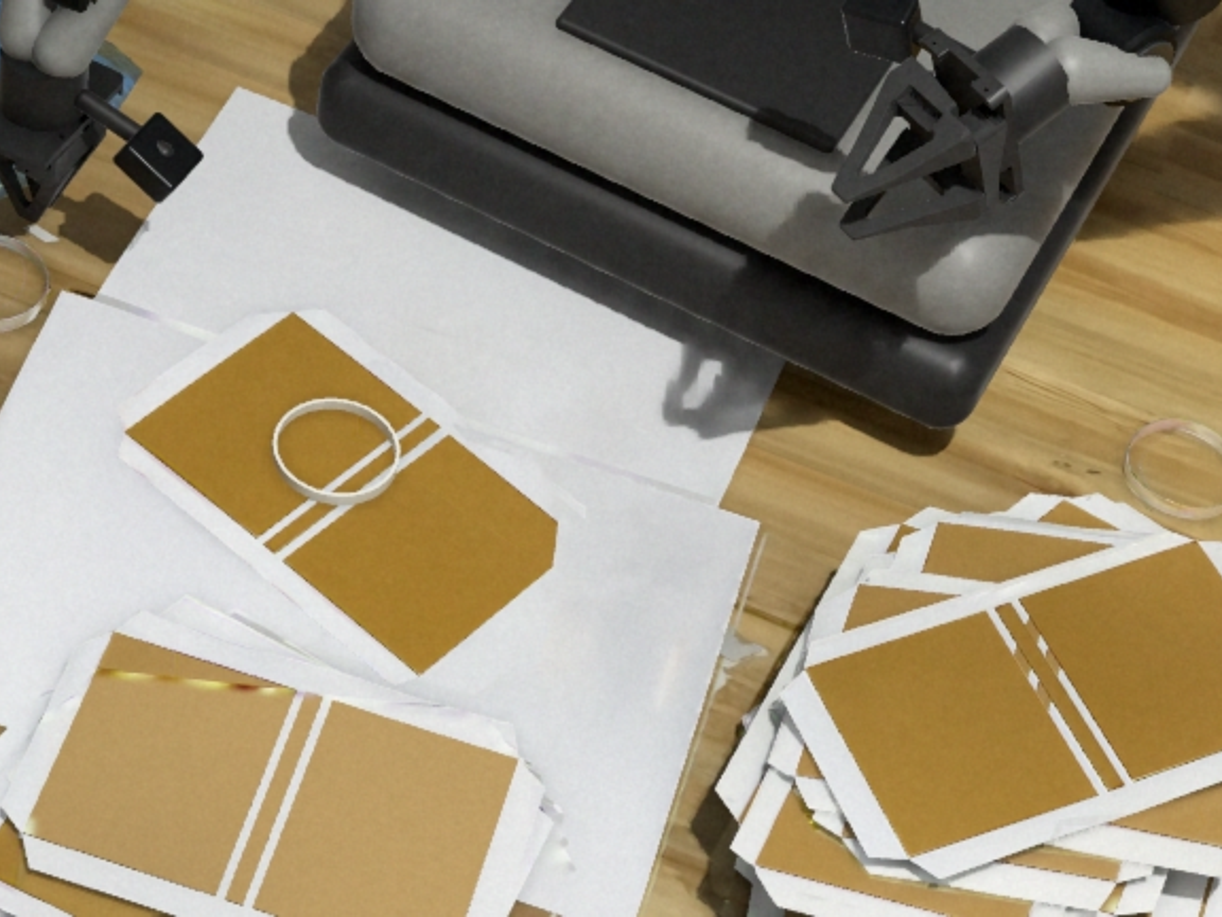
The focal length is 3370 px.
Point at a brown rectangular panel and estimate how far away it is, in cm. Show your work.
Location: (355, 816)
Opposite edges: (38, 726), (517, 872)
Span in pixels = sqrt((517 - 38)^2 + (872 - 726)^2) = 501 px
True span: about 29.3 cm
Distance from the camera = focal length * true span / span in pixels = 3370 * 29.3 / 501 = 197.1 cm
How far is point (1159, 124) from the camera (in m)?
2.489
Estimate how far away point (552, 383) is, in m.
2.227
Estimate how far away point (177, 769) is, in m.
1.966
